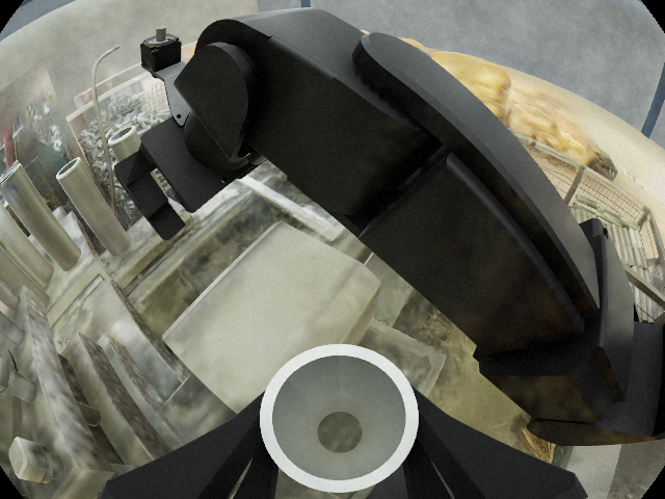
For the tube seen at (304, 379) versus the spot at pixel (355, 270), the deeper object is the spot at pixel (355, 270).
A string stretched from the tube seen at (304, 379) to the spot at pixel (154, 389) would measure 203 mm.
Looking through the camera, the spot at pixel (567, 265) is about 75 mm away.
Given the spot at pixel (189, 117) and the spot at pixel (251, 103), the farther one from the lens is the spot at pixel (189, 117).
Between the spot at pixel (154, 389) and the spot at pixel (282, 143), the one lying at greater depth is the spot at pixel (154, 389).
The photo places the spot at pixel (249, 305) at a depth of 177 mm.
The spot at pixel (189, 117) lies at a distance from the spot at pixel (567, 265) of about 206 mm.
